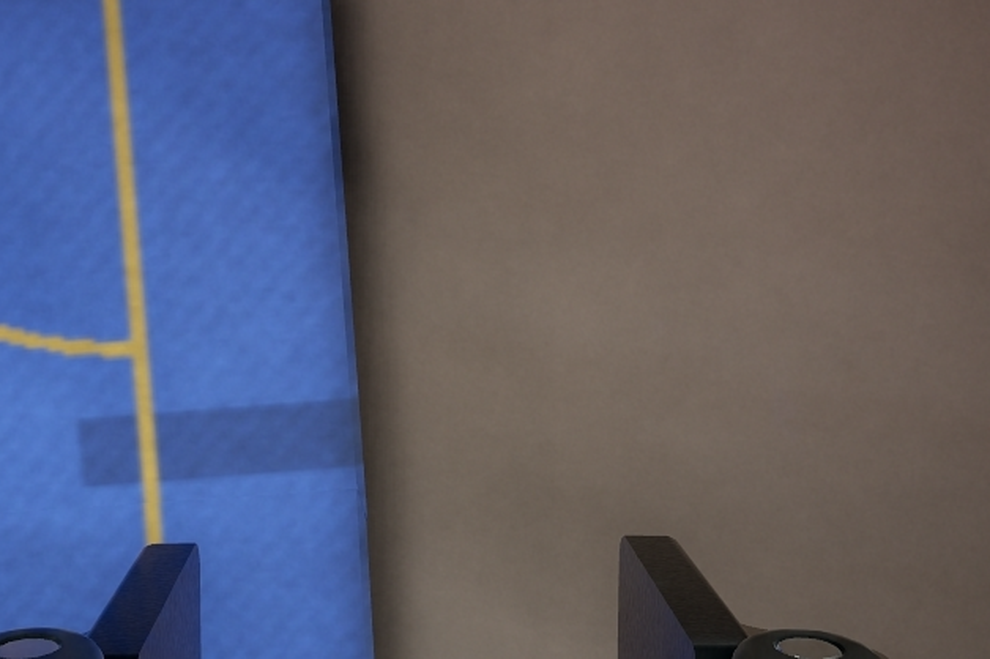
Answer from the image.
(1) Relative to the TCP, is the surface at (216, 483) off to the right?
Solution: No.
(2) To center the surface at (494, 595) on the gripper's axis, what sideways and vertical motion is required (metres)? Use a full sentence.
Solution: Aligning the claw with the surface at (494, 595) in the end effector's frame takes 0.014 metres to the right and 0.014 metres down.
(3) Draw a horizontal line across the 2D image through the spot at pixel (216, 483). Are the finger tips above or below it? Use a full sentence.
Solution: In the 2D image, the finger tips are below the spot at pixel (216, 483).
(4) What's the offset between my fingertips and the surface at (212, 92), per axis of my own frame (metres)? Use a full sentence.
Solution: The TCP reaches the surface at (212, 92) after a tool-frame translation of 0.028 metres to the left, 0.062 metres up and 0.042 metres forward.
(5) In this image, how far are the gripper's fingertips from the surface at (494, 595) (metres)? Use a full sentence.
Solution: The Euclidean distance from the gripper fingertips to the surface at (494, 595) is 0.055 metres.
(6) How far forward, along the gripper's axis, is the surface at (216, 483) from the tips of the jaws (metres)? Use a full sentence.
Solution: To be level with the surface at (216, 483), the gripper must still advance 0.040 metres.
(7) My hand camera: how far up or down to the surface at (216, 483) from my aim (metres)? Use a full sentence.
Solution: In the gripper frame, the vertical correction needed to align with the surface at (216, 483) is 0.006 metres up.
